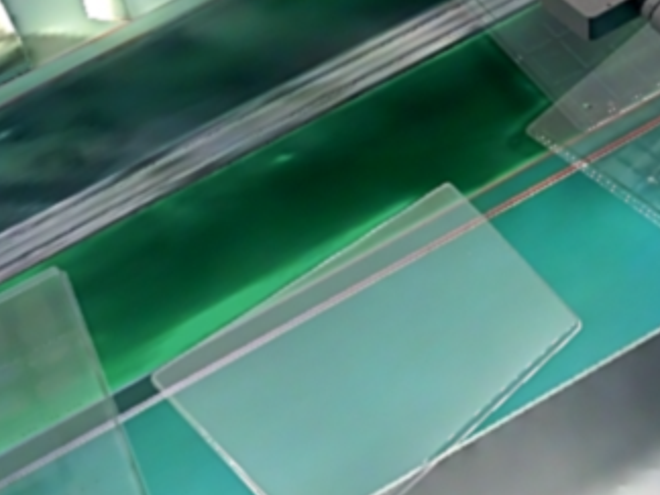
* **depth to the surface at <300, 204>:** 4.4ft
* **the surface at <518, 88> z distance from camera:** 4.5ft
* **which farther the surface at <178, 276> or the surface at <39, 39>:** the surface at <39, 39>
